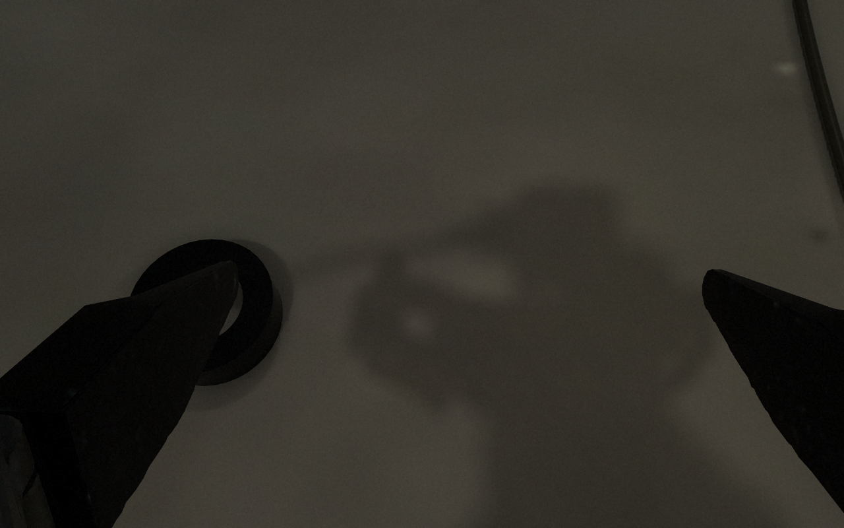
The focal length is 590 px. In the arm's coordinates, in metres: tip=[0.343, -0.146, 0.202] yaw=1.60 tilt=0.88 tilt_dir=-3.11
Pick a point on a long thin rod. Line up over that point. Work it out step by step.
Long thin rod: at (830, 128)
Going straight down, the gripper lands at: (450, 389)
Error right in the picture ≈ 0.185 m
Error up in the picture ≈ 0.132 m
Picture right, in the arm's axes = (cos(yaw), sin(yaw)) = (cos(1.60), sin(1.60)) = (-0.029, 1.000)
Picture up, in the arm's axes = (-sin(yaw), cos(yaw)) = (-1.000, -0.029)
Move = error right × picture right + error up × picture up = 0.185 × (-0.029, 1.000) + 0.132 × (-1.000, -0.029) = (-0.137, 0.181) m
Target = tip + move = (0.343, -0.146) + (-0.137, 0.181) = (0.206, 0.035) m
Distance to move = √((-0.137)² + 0.181²) = 0.227 m
Already lined up (within 0.02 m)? 0.227 ≥ 0.02, so no
